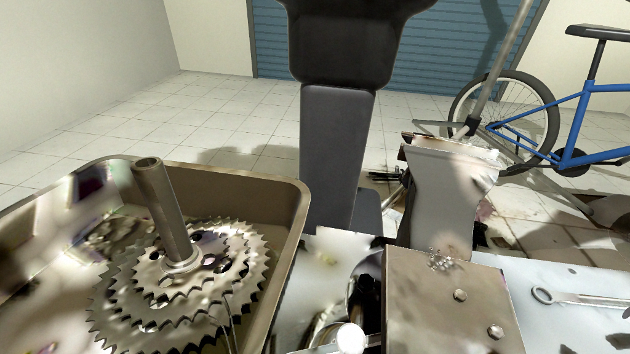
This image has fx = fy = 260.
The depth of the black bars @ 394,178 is 166.7cm.
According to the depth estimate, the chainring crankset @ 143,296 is 24.2cm from the camera.
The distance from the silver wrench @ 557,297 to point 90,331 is 48.6cm.
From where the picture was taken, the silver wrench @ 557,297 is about 30.5cm away.
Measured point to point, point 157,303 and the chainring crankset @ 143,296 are 1.4cm apart.
